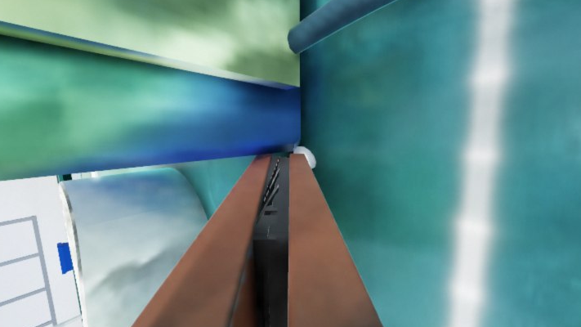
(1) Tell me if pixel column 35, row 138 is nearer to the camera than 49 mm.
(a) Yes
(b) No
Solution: a
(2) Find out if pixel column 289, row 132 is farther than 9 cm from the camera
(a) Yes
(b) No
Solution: b
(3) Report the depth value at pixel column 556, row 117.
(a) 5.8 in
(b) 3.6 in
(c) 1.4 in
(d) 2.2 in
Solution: c
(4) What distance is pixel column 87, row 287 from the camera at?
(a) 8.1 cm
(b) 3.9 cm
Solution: a
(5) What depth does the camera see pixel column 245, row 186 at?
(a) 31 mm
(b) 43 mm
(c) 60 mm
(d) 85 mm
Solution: b
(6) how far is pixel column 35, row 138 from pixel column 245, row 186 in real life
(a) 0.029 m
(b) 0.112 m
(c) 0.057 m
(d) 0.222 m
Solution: a
